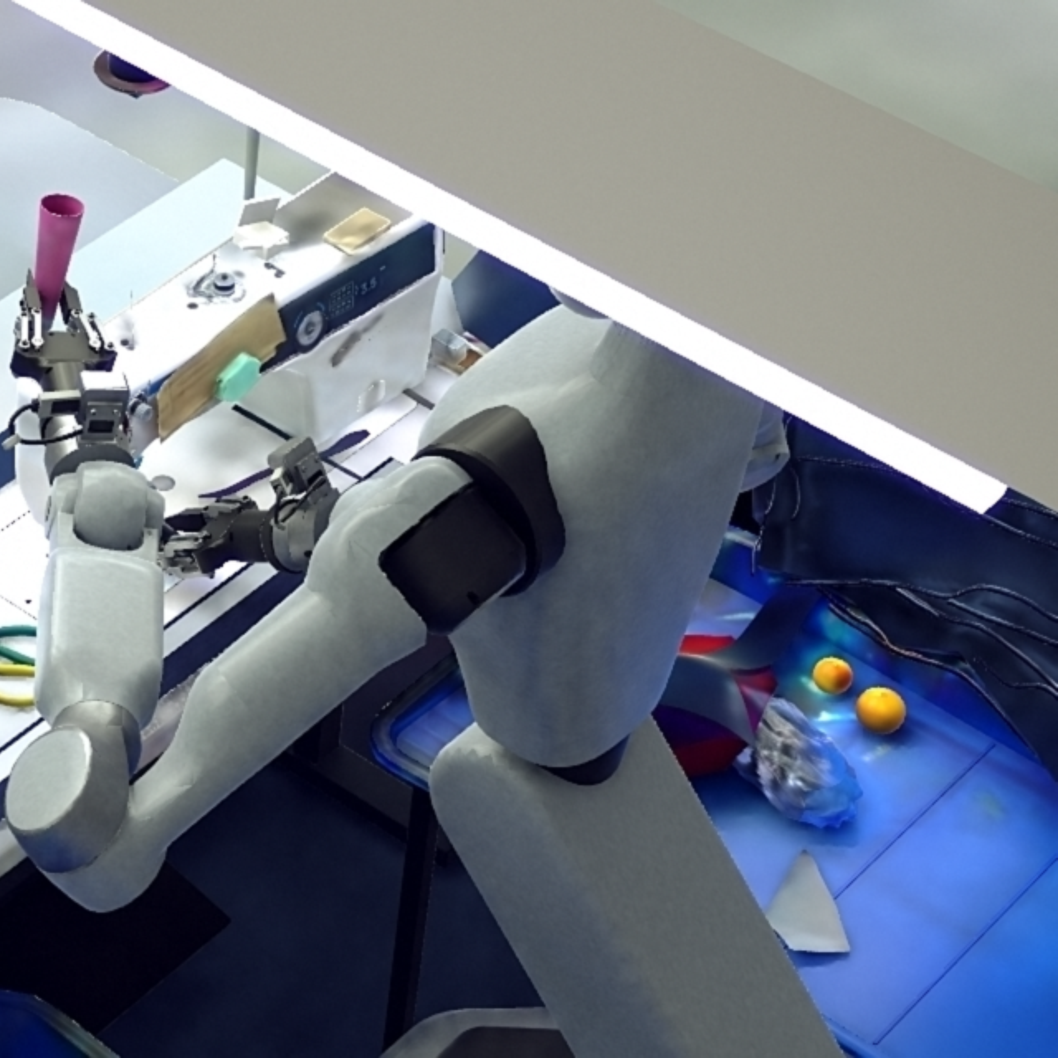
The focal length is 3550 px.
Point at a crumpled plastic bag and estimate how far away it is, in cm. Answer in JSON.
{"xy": [799, 777], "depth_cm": 348.4}
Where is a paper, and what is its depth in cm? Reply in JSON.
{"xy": [805, 906], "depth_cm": 341.5}
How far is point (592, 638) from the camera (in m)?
2.832
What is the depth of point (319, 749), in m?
4.157
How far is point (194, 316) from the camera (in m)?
3.344
